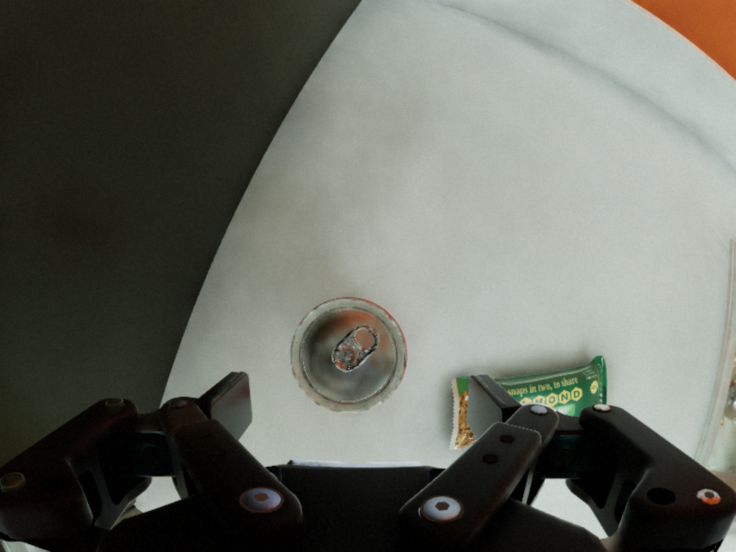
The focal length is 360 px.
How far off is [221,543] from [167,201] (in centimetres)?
19.4

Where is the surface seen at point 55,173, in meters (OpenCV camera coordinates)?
(-0.124, -0.041, 0.101)

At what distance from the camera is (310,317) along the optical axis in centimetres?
16.4

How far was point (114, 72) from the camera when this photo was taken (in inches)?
4.28

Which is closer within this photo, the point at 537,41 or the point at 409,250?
the point at 409,250

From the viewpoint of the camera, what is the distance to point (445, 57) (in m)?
0.311

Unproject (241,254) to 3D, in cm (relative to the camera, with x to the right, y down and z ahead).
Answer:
(-10.0, -1.7, 27.4)

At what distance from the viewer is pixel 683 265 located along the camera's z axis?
276mm

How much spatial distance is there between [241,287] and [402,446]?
17.3 centimetres

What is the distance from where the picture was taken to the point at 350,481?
0.204 feet

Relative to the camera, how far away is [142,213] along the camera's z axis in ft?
0.552

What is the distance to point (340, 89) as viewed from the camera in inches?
11.88

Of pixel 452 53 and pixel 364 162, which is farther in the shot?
pixel 452 53

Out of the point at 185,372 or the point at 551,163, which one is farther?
the point at 551,163

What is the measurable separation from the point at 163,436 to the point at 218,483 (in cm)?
4.6

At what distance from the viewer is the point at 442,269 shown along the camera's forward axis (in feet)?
0.896

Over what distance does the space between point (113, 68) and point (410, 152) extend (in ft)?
0.763

